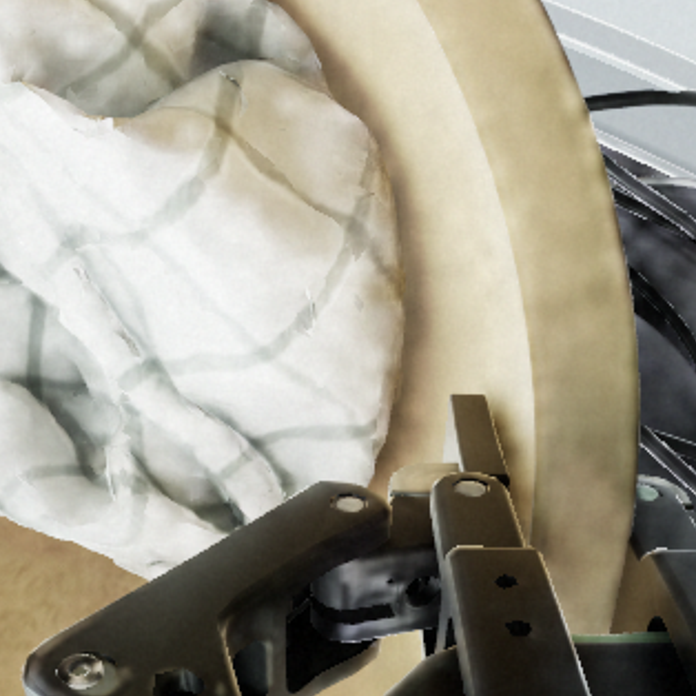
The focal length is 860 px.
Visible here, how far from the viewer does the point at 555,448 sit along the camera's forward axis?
112 millimetres

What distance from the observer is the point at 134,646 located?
86mm

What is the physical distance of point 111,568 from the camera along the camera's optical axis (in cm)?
28.5

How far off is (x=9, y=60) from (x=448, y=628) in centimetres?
13.0

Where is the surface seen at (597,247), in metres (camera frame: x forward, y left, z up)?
(0.103, -0.031, 0.013)

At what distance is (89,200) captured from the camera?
16.6cm

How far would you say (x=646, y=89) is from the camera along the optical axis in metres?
0.25

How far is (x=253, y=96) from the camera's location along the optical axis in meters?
0.19

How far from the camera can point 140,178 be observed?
0.16 m

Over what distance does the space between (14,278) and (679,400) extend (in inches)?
8.56

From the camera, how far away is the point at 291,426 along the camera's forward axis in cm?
22.5

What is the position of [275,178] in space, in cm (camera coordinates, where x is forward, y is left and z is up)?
(18.2, 1.6, 3.6)

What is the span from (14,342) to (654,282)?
244mm
